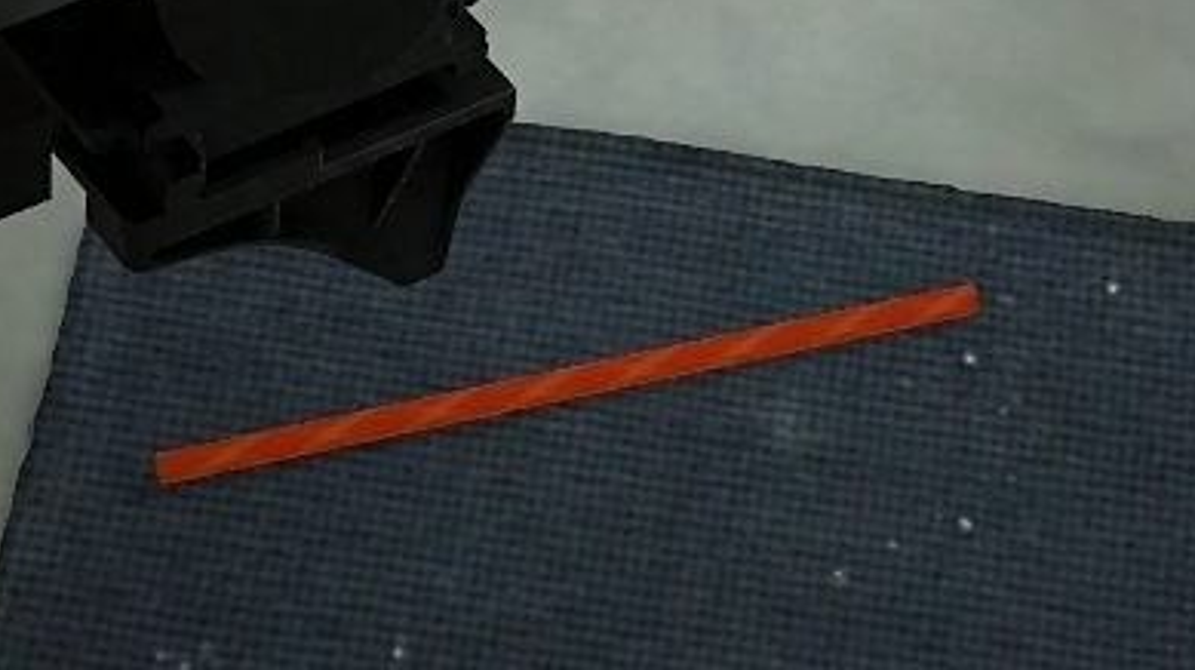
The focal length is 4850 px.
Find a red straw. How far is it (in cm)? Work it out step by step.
Location: (551, 382)
Edge pixels: (157, 469), (976, 298)
Apparent size = sqrt((976 - 157)^2 + (469 - 298)^2) = 837 px
True size: about 22.5 cm
Distance from the camera = focal length * true size / apparent size = 4850 * 22.5 / 837 = 130.4 cm
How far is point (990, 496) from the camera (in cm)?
127.7
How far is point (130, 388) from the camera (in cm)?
128.1
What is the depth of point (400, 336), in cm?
129.5
